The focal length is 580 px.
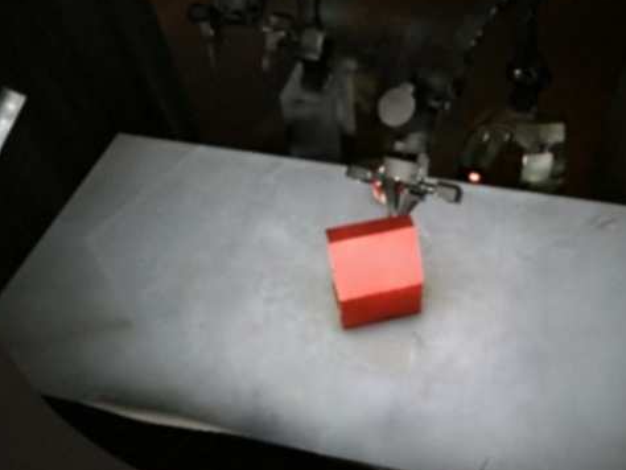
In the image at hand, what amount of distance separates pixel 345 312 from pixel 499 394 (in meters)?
0.28

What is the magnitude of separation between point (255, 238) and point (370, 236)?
0.33 metres

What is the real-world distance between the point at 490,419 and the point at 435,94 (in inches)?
20.20

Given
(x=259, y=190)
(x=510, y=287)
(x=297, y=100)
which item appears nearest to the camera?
(x=510, y=287)

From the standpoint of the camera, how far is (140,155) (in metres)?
1.33

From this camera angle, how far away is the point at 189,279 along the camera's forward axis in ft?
3.62

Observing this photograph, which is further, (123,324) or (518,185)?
(518,185)

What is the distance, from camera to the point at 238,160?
1290 millimetres

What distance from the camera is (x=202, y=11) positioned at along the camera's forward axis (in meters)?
1.00

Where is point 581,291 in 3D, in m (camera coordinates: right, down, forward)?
(0.479, 0.101, 0.989)

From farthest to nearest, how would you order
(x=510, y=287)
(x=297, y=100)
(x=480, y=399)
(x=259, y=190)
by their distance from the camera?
(x=297, y=100) → (x=259, y=190) → (x=510, y=287) → (x=480, y=399)

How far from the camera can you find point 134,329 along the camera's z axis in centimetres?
105.0

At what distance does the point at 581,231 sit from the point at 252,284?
2.078ft

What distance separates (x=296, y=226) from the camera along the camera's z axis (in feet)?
3.79

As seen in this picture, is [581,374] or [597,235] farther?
[597,235]

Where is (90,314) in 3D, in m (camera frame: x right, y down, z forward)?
(-0.386, 0.140, 1.080)

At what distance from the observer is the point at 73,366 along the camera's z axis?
1.02m

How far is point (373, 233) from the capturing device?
35.22 inches

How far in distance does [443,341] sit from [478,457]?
0.20 meters

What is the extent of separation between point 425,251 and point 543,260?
0.22 meters

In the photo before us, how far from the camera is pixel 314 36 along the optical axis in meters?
1.29

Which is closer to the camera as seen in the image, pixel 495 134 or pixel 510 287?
pixel 510 287

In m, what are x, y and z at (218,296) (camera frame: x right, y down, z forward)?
(-0.167, 0.110, 1.073)
